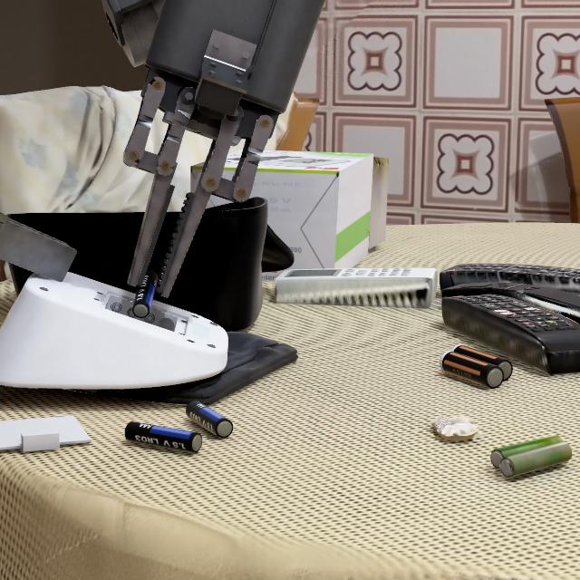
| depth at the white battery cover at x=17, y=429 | 813 millimetres |
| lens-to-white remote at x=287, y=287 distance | 1173 millimetres |
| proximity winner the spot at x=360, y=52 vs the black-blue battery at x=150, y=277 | The black-blue battery at x=150, y=277 |
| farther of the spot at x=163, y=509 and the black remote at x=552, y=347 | The black remote at x=552, y=347 |
